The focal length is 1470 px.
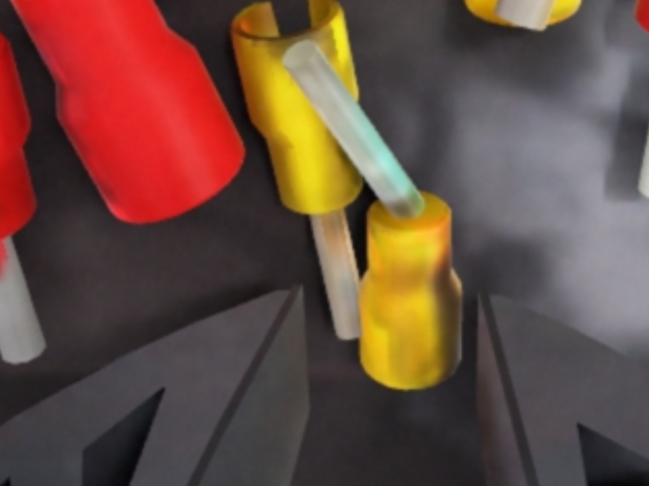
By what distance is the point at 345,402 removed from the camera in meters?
0.12

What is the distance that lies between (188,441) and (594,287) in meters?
0.04

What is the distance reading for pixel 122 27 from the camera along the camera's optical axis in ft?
0.32

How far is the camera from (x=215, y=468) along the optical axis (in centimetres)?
8.5

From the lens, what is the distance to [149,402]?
3.61 inches

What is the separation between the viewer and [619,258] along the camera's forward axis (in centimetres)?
11.5

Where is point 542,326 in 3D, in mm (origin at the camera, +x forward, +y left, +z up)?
(100, -15, -6)

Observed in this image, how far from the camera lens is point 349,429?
0.416 ft

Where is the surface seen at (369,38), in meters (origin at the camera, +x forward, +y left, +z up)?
(0.106, -0.003, 0.015)

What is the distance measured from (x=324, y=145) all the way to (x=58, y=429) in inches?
1.13

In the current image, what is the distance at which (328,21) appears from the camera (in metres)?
0.10

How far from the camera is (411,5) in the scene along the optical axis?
0.10 m

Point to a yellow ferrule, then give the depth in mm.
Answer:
(392, 344), 111 mm

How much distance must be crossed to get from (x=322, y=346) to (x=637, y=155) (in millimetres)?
31
